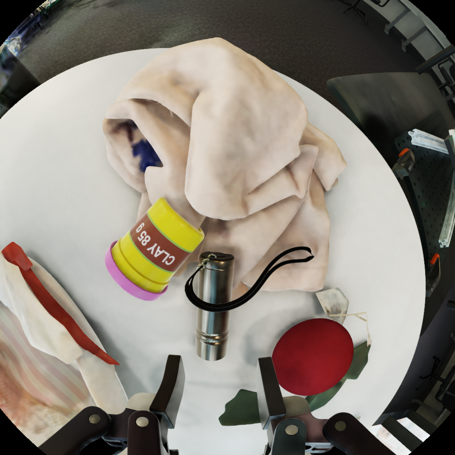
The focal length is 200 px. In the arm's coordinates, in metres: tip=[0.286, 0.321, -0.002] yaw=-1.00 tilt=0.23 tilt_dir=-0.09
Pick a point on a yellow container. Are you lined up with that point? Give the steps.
Yellow container: pixel (164, 237)
Going straight down, the gripper lands at: (213, 332)
Error right in the picture ≈ -0.029 m
Error up in the picture ≈ 0.072 m
Picture right, in the arm's axes = (cos(yaw), sin(yaw)) = (cos(-1.00), sin(-1.00)) = (0.540, -0.841)
Picture up, in the arm's axes = (-sin(yaw), cos(yaw)) = (0.841, 0.540)
Move = error right × picture right + error up × picture up = -0.029 × (0.540, -0.841) + 0.072 × (0.841, 0.540) = (0.045, 0.063) m
Target = tip + move = (0.286, 0.321) + (0.045, 0.063) = (0.331, 0.384) m
Length of the move = √(0.045² + 0.063²) = 0.077 m
Lined up (within 0.02 m)? 0.077 ≥ 0.02, so no
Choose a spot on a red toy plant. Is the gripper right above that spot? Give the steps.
Red toy plant: pixel (299, 366)
Going straight down, the gripper lands at: (213, 332)
Error right in the picture ≈ 0.058 m
Error up in the picture ≈ -0.021 m
Picture right, in the arm's axes = (cos(yaw), sin(yaw)) = (cos(-1.00), sin(-1.00)) = (0.540, -0.841)
Picture up, in the arm's axes = (-sin(yaw), cos(yaw)) = (0.841, 0.540)
Move = error right × picture right + error up × picture up = 0.058 × (0.540, -0.841) + (-0.021) × (0.841, 0.540) = (0.014, -0.060) m
Target = tip + move = (0.286, 0.321) + (0.014, -0.060) = (0.300, 0.261) m
Length of the move = √(0.014² + (-0.060)²) = 0.062 m
Lined up (within 0.02 m)? 0.062 ≥ 0.02, so no
